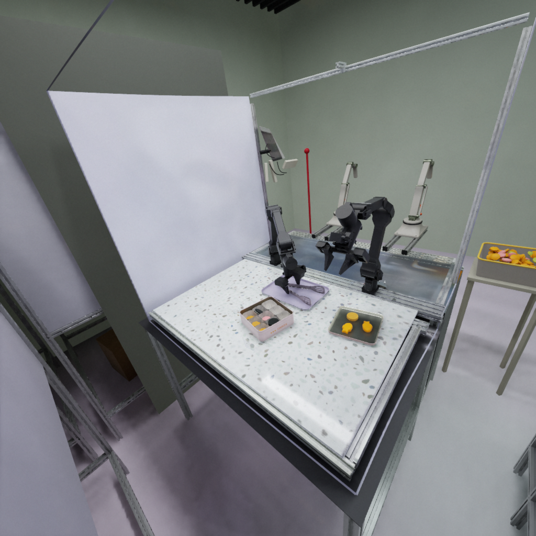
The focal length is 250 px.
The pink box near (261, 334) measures 19.4 centimeters across.
